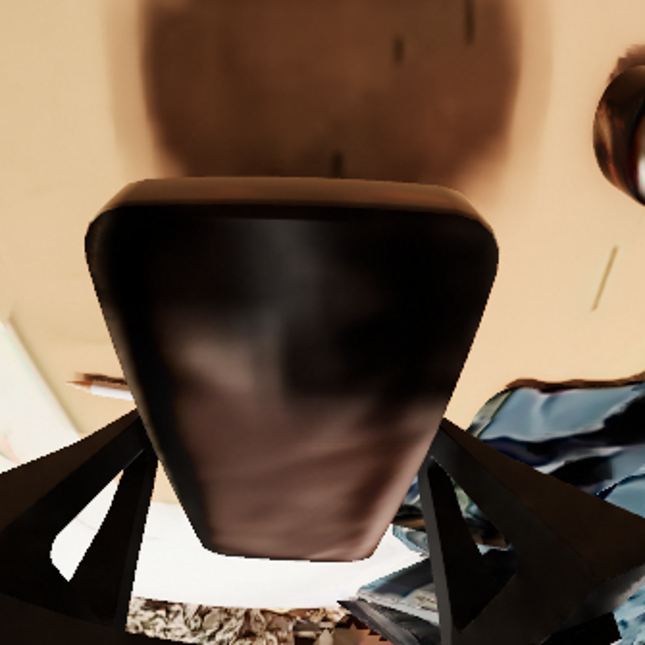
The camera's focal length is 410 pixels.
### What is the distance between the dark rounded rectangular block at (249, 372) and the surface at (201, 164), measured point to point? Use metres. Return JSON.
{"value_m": 0.079}

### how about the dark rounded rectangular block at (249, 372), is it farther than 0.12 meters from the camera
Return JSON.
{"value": false}

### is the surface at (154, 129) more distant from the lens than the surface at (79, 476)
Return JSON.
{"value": true}

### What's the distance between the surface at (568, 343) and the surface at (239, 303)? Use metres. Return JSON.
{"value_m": 0.191}

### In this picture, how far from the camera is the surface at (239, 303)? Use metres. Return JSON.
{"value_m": 0.072}

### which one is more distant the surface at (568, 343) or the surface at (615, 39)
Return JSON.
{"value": "surface at (568, 343)"}

